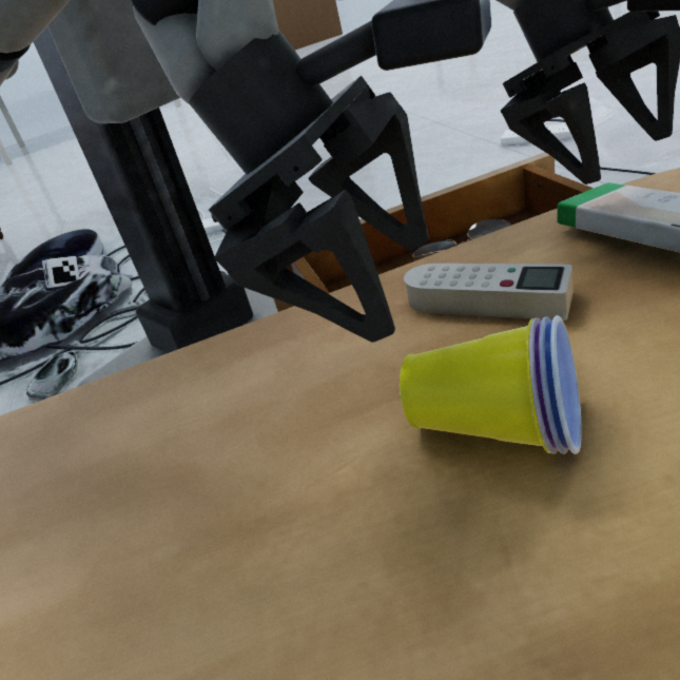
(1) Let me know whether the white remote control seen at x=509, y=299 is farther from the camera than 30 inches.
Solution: No.
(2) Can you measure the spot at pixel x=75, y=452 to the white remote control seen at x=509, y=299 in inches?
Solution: 13.6
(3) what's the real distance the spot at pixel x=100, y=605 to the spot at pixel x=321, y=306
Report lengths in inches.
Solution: 8.3
